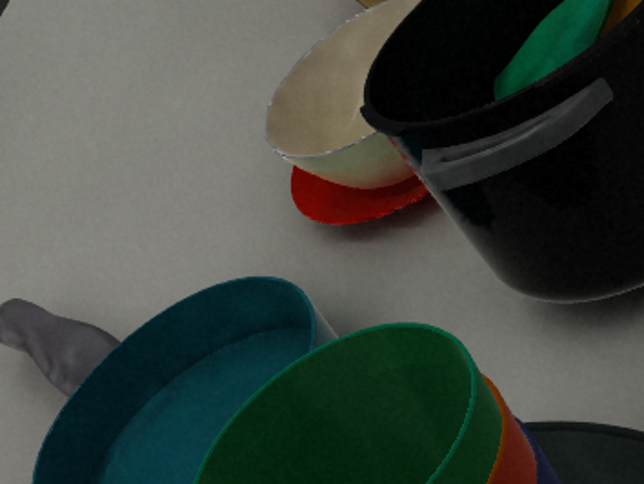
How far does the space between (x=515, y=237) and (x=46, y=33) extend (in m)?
0.478

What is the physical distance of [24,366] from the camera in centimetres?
88.5

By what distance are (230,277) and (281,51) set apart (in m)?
0.143

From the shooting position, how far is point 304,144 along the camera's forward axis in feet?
2.743

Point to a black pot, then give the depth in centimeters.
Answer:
[557,222], 66.8 centimeters

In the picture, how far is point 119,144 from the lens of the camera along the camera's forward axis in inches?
38.48

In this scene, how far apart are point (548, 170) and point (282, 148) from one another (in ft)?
0.601

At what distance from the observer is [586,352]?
0.697m

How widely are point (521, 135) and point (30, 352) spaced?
0.889ft

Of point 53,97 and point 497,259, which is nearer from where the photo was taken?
point 497,259

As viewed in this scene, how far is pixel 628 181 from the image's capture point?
0.658 metres

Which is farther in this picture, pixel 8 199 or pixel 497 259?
pixel 8 199

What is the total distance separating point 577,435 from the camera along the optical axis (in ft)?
2.013

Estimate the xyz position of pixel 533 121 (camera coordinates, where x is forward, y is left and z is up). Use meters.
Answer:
(0.642, -0.059, 0.034)

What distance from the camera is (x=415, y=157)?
0.681 metres

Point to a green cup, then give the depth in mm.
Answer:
[290, 472], 570 mm

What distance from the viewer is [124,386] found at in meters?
0.807

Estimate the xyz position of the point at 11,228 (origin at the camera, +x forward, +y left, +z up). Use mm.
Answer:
(977, 131, 6)
